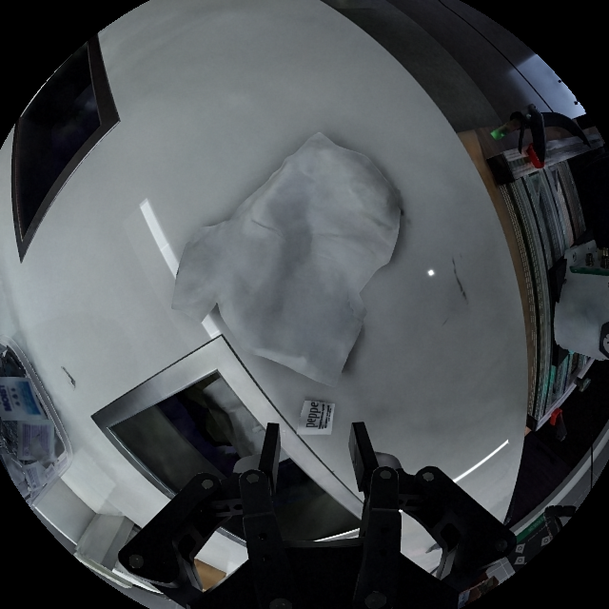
Query: How far away from the viewer does the small white packet located at (311, 424) sit? In centimeters, please.
Result: 14.1 centimetres.
Query: I need to know: is the spot at pixel (97, 286) nearer the camera than the spot at pixel (284, 176) is? (Y/N)
Result: N.
Query: How much distance separates the camera from the crumpled sheet located at (324, 244)? In centimeters, please.
Result: 12.2 centimetres.
Query: Tell me if the spot at pixel (385, 329) is beyond 20 centimetres from the camera. (Y/N)
Result: N.
Query: Please tell me the depth of the spot at pixel (462, 350) as seen from the camera. In centimeters, please.
Result: 13.8 centimetres.
Query: Camera-to-spot at pixel (521, 390) range? In centimeters, please.
Result: 15.1 centimetres.
Query: From this vantage point, how far off is the spot at pixel (142, 450)? In centimeters, please.
Result: 16.7 centimetres.
Query: i need the depth for the spot at pixel (108, 189)
In centimeters, please.
Result: 11.0 centimetres.
